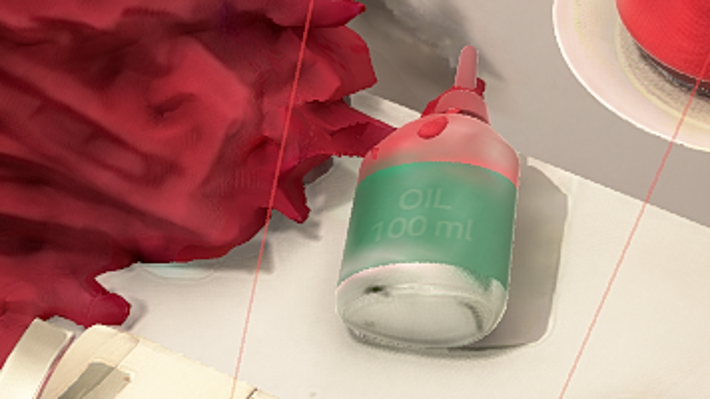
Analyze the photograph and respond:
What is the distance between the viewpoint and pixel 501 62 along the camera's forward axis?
3.543 ft

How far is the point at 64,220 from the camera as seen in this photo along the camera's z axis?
2.917 feet

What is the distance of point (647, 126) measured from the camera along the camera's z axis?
774 mm

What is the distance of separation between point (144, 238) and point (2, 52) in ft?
0.253

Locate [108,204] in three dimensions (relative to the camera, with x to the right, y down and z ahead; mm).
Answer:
(-79, 2, 888)

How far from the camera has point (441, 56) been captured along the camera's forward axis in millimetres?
1094

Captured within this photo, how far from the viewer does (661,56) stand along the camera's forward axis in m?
0.789

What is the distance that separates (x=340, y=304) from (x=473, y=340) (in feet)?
0.144

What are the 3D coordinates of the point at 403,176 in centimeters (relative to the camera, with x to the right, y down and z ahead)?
(1.6, -0.7, 89.0)

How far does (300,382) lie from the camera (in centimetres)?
87.1

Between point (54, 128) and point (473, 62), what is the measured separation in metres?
0.158

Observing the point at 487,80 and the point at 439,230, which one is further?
the point at 487,80

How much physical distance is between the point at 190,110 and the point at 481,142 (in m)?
0.095

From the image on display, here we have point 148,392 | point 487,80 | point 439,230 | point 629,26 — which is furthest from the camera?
point 487,80

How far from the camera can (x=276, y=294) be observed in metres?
0.899

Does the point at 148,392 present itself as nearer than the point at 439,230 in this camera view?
Yes

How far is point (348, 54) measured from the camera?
3.152 ft

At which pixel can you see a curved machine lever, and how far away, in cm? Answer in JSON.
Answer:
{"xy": [30, 364], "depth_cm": 57.7}
